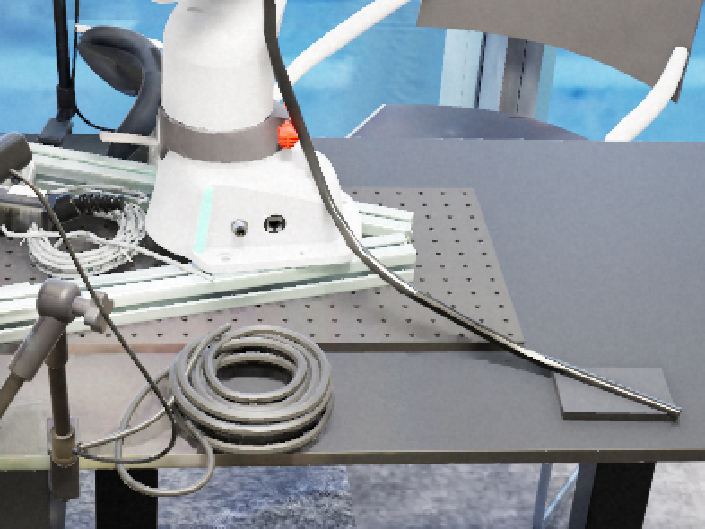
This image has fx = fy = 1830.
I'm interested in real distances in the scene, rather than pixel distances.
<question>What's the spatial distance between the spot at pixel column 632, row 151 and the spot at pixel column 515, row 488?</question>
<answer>approximately 0.84 m</answer>
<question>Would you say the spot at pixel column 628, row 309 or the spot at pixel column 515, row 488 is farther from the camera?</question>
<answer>the spot at pixel column 515, row 488</answer>
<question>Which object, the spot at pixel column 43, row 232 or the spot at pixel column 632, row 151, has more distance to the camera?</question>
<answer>the spot at pixel column 632, row 151</answer>
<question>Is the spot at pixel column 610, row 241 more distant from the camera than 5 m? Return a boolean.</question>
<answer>false</answer>
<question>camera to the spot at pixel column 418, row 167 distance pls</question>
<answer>approximately 2.16 m</answer>
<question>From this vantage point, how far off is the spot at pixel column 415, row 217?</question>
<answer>approximately 2.04 m</answer>
